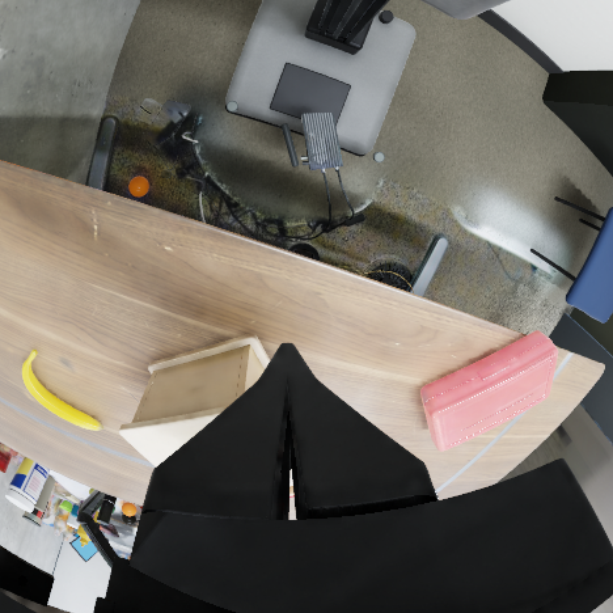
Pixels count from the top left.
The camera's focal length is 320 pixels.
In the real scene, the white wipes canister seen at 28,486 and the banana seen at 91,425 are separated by 72.2 centimeters, point to point.
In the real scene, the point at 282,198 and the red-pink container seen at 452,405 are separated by 94.7 centimeters, point to point.
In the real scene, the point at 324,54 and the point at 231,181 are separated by 55.3 centimeters, point to point.
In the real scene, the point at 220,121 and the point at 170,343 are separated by 91.3 centimeters, point to point.
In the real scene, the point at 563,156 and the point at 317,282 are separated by 155.9 centimeters, point to point.
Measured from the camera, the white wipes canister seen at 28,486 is 64.3 centimeters away.
